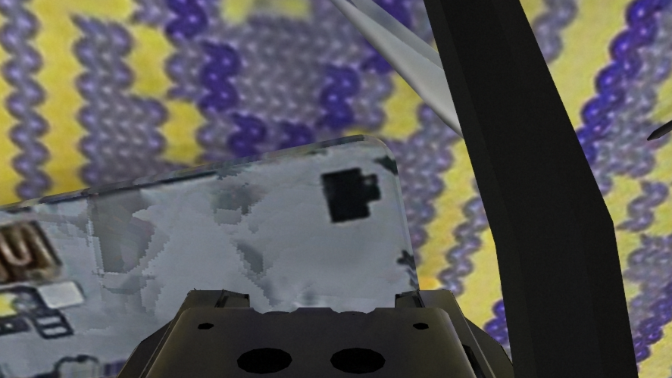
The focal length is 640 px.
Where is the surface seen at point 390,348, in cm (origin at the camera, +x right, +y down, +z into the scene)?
(0.6, 1.8, 7.2)

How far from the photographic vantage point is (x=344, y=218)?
19.6 centimetres

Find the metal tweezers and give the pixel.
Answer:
[378, 30]

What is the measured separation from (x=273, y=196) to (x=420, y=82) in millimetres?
55

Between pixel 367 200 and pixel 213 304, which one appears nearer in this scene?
pixel 213 304

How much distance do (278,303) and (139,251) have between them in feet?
0.159

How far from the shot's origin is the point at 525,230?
19 millimetres

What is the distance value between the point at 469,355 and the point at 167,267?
122 mm

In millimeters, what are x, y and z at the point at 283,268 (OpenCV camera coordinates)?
(-17, 26, 207)

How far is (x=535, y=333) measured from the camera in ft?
0.063

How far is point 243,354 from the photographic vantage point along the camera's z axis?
0.071 metres

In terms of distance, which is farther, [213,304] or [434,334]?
[213,304]

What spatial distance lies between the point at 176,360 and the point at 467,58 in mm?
58

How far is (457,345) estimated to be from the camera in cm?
7.4

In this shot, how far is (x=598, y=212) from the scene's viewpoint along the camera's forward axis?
19mm

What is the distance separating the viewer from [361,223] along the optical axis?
19.7cm

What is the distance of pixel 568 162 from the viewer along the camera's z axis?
0.019 metres

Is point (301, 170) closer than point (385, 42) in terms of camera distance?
No
